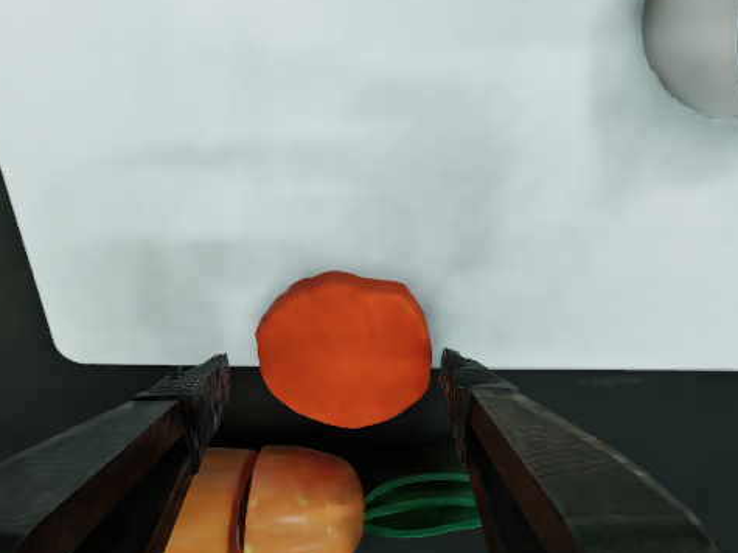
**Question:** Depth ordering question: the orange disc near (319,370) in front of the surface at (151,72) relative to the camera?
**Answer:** no

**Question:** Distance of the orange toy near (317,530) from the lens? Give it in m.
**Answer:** 0.161 m

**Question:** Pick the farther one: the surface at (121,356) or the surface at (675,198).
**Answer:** the surface at (121,356)

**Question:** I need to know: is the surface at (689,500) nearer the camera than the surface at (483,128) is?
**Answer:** no

